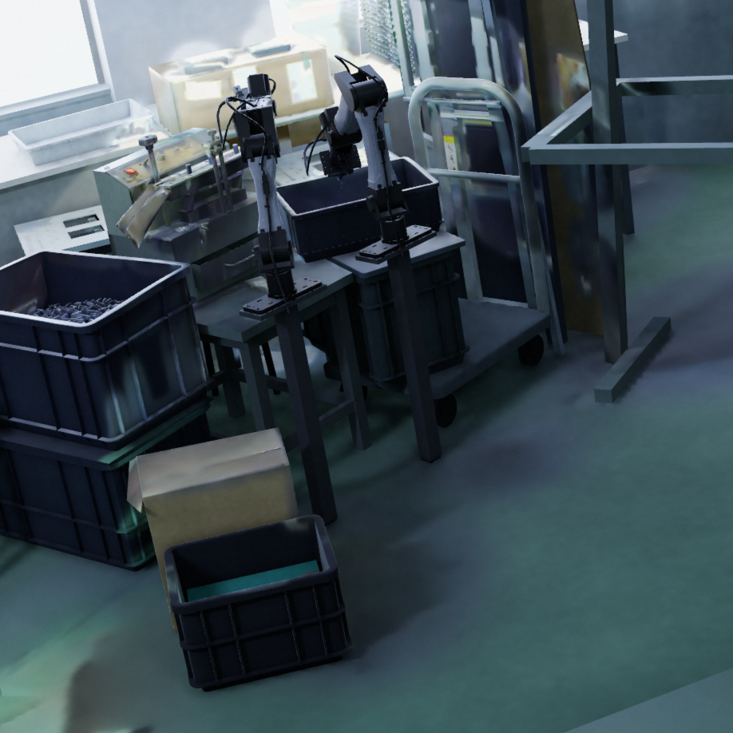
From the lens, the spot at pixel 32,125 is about 5.23 m away.
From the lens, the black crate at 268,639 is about 3.59 m away.
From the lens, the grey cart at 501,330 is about 4.80 m away.
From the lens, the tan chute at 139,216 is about 4.28 m away.
